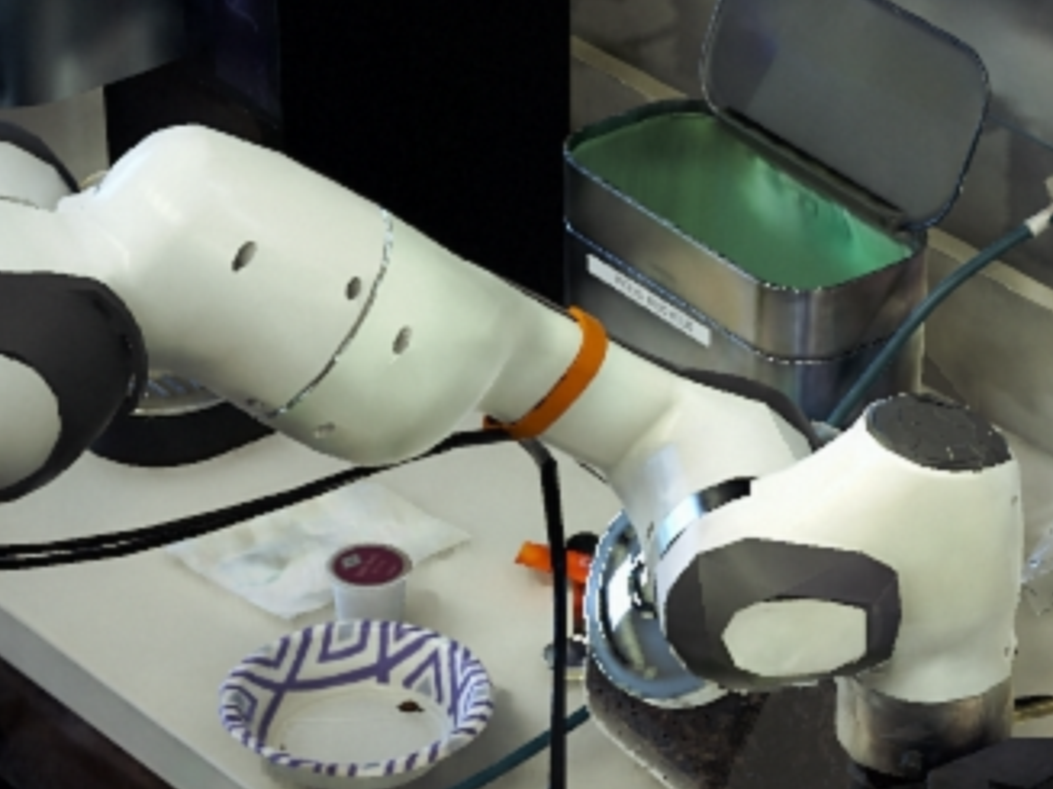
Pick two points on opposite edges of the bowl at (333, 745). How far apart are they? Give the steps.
Real size ≈ 15.1 cm
Edge pixels: (219, 706), (491, 706)
Size in pixels = 491 - 219 = 272 px
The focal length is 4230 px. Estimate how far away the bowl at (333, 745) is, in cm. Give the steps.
Distance from the camera = focal length * real size / size in pixels = 4230 * 15.1 / 272 = 234.8 cm
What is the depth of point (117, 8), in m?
2.578
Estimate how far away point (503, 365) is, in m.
1.988
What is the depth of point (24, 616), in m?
2.491
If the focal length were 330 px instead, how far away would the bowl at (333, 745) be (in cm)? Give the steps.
Distance from the camera = focal length * real size / size in pixels = 330 * 15.1 / 272 = 18.3 cm
